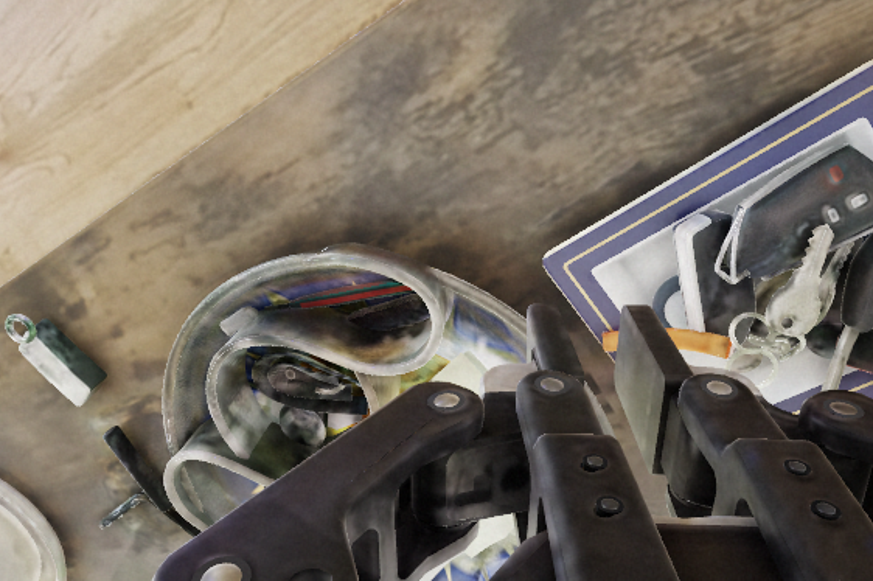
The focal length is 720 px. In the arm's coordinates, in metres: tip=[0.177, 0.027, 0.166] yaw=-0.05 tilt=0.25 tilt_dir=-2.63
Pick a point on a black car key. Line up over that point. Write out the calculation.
Black car key: at (872, 274)
Going straight down, the gripper lands at: (611, 124)
Offset right in the picture ≈ 0.114 m
Offset up in the picture ≈ -0.045 m
Picture right, in the arm's axes = (cos(yaw), sin(yaw)) = (cos(-0.05), sin(-0.05)) = (0.999, -0.050)
Picture up, in the arm's axes = (-sin(yaw), cos(yaw)) = (0.050, 0.999)
Move = offset right · picture right + offset up · picture up = 0.114 · (0.999, -0.050) + (-0.045) · (0.050, 0.999) = (0.112, -0.051) m
Goal = tip + move = (0.177, 0.027) + (0.112, -0.051) = (0.289, -0.024) m
Distance to move = √(0.112² + (-0.051)²) = 0.123 m
Already lined up (within 0.02 m)? 0.123 ≥ 0.02, so no
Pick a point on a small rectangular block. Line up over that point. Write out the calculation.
Small rectangular block: at (38, 344)
Going straight down, the gripper lands at: (611, 124)
Offset right in the picture ≈ -0.338 m
Offset up in the picture ≈ -0.163 m
Picture right, in the arm's axes = (cos(yaw), sin(yaw)) = (cos(-0.05), sin(-0.05)) = (0.999, -0.050)
Picture up, in the arm's axes = (-sin(yaw), cos(yaw)) = (0.050, 0.999)
Move = offset right · picture right + offset up · picture up = -0.338 · (0.999, -0.050) + (-0.163) · (0.050, 0.999) = (-0.346, -0.146) m
Goal = tip + move = (0.177, 0.027) + (-0.346, -0.146) = (-0.169, -0.119) m
Distance to move = √((-0.346)² + (-0.146)²) = 0.376 m
Already lined up (within 0.02 m)? 0.376 ≥ 0.02, so no
